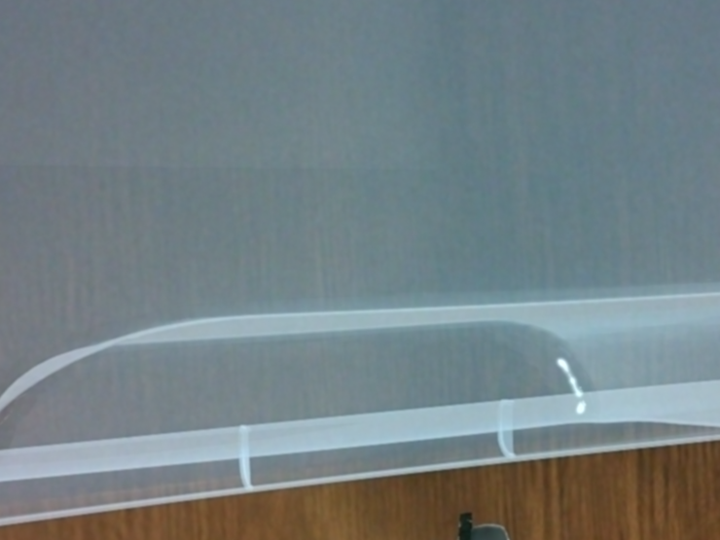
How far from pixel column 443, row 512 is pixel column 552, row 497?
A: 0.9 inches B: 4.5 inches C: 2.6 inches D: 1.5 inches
A: 0.9 inches
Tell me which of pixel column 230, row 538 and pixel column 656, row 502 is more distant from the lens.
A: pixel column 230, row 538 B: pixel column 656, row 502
B: pixel column 656, row 502
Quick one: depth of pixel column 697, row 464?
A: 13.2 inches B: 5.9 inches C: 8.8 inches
C: 8.8 inches
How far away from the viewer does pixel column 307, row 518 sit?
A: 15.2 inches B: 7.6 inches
B: 7.6 inches
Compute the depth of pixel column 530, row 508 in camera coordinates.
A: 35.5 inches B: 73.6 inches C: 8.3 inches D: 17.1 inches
C: 8.3 inches
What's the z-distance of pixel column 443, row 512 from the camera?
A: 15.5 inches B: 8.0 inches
B: 8.0 inches
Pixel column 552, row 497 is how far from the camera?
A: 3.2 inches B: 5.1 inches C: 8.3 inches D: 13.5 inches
C: 8.3 inches
